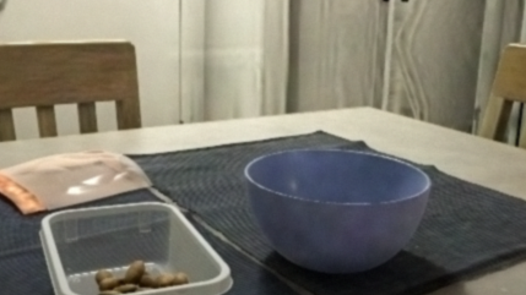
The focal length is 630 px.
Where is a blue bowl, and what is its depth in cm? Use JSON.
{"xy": [351, 213], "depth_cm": 44.4}
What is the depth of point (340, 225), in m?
0.448
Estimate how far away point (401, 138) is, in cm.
95.9
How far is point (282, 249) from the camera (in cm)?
48.5
